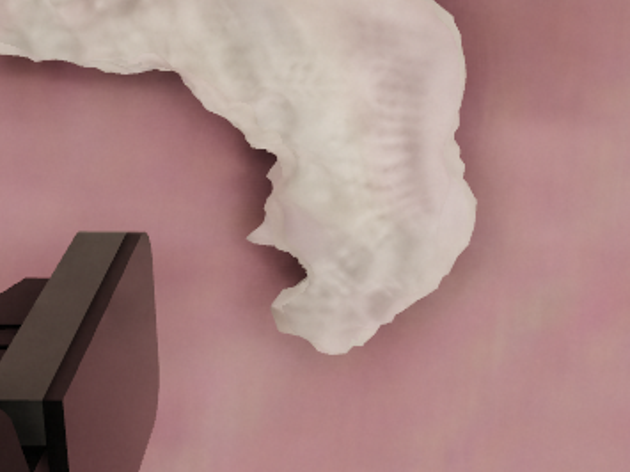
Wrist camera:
(1) How much further along its pointing direction must the tool tip go to reach the level of the crumpled white scrap in centimeters?
Solution: 2.3 cm.
(2) In the wrist camera image, does the gripper need to move up or down to point straight at the crumpled white scrap?
Solution: Up.
(3) how far should the hand go to the side and up or down to be in front of the spot at (251, 98)
(in centimeters)
Solution: 2.0 cm left / 1.8 cm up.
(4) Side offset from my fingertips to the crumpled white scrap in centimeters?
Solution: 0.7 cm left.
(5) Where do I need to move, side to side and up and down, to be pointing at the spot at (456, 220) in centimeters?
Solution: 0.5 cm right / 0.2 cm up.
(6) Side offset from my fingertips to the spot at (132, 55) in centimeters?
Solution: 3.4 cm left.
(7) Looking down the gripper's axis, how far ahead of the tips is the spot at (456, 220) in centimeters?
Solution: 2.5 cm.
